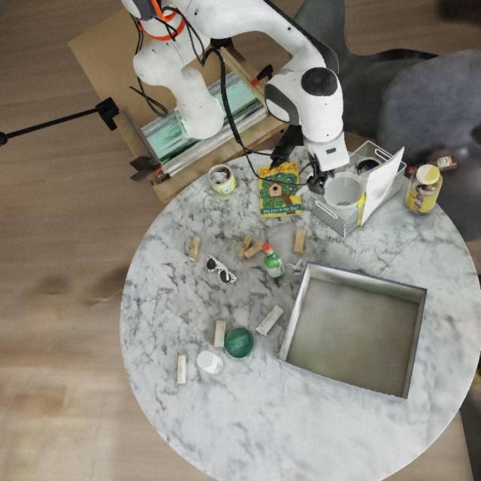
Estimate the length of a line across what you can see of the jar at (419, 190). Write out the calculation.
Actual size ≈ 7.8 cm
Edge pixels: (408, 188), (437, 195)
Size in the image = √((437 − 408)² + (195 − 188)²) = 30 px
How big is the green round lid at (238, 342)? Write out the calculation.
Actual size ≈ 8.6 cm
Edge pixels: (228, 353), (250, 332)
Size in the image = √((250 − 228)² + (353 − 332)²) = 30 px
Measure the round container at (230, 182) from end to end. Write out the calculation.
Actual size ≈ 10.4 cm
Edge pixels: (215, 165), (229, 193)
Size in the image = √((229 − 215)² + (193 − 165)²) = 31 px
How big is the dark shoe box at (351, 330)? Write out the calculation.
Actual size ≈ 32.5 cm
Edge pixels: (290, 315), (417, 347)
Size in the image = √((417 − 290)² + (347 − 315)²) = 131 px
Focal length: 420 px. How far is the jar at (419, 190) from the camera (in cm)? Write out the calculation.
Depth = focal length × actual size ÷ size in the image = 420 × 7.8 ÷ 30 = 109.2 cm
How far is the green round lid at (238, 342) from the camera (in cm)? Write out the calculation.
Depth = focal length × actual size ÷ size in the image = 420 × 8.6 ÷ 30 = 120.4 cm
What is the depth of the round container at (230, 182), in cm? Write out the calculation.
Depth = focal length × actual size ÷ size in the image = 420 × 10.4 ÷ 31 = 140.9 cm
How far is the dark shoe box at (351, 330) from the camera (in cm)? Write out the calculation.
Depth = focal length × actual size ÷ size in the image = 420 × 32.5 ÷ 131 = 104.2 cm
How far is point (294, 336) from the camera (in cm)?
116.0
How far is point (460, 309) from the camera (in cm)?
109.4
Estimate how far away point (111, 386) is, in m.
2.007
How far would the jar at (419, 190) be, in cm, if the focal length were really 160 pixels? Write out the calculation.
Depth = focal length × actual size ÷ size in the image = 160 × 7.8 ÷ 30 = 41.6 cm
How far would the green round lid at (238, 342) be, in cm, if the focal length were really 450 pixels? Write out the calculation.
Depth = focal length × actual size ÷ size in the image = 450 × 8.6 ÷ 30 = 129.0 cm
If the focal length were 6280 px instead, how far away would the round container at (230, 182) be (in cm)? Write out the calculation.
Depth = focal length × actual size ÷ size in the image = 6280 × 10.4 ÷ 31 = 2106.8 cm
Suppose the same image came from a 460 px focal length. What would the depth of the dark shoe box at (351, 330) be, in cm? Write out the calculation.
Depth = focal length × actual size ÷ size in the image = 460 × 32.5 ÷ 131 = 114.1 cm
